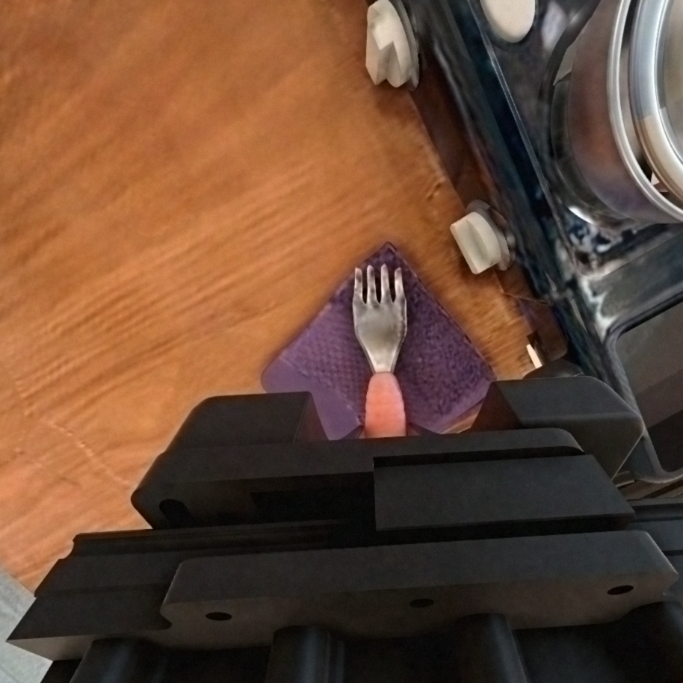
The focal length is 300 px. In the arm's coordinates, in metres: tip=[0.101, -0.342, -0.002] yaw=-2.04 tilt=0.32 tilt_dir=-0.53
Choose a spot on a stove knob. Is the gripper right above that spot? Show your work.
Stove knob: pixel (382, 21)
Going straight down, the gripper lands at: (381, 415)
Gap right in the picture ≈ 0.008 m
Gap up in the picture ≈ 0.178 m
Picture right, in the arm's axes = (cos(yaw), sin(yaw)) = (cos(-2.04), sin(-2.04)) = (-0.452, -0.892)
Picture up, in the arm's axes = (-sin(yaw), cos(yaw)) = (0.892, -0.452)
Move = gap right × picture right + gap up × picture up = 0.008 × (-0.452, -0.892) + 0.178 × (0.892, -0.452) = (0.155, -0.088) m
New position = tip + move = (0.101, -0.342) + (0.155, -0.088) = (0.256, -0.430) m
Distance to move = √(0.155² + (-0.088)²) = 0.178 m
Lined up (within 0.02 m)? 0.178 ≥ 0.02, so no
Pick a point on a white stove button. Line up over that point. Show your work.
White stove button: pixel (507, 13)
Going straight down, the gripper lands at: (381, 415)
Gap right in the picture ≈ 0.051 m
Gap up in the picture ≈ 0.171 m
Picture right, in the arm's axes = (cos(yaw), sin(yaw)) = (cos(-2.04), sin(-2.04)) = (-0.452, -0.892)
Picture up, in the arm's axes = (-sin(yaw), cos(yaw)) = (0.892, -0.452)
Move = gap right × picture right + gap up × picture up = 0.051 × (-0.452, -0.892) + 0.171 × (0.892, -0.452) = (0.129, -0.123) m
New position = tip + move = (0.101, -0.342) + (0.129, -0.123) = (0.230, -0.465) m
Distance to move = √(0.129² + (-0.123)²) = 0.178 m
Lined up before moving (within 0.02 m)? 0.178 ≥ 0.02, so no
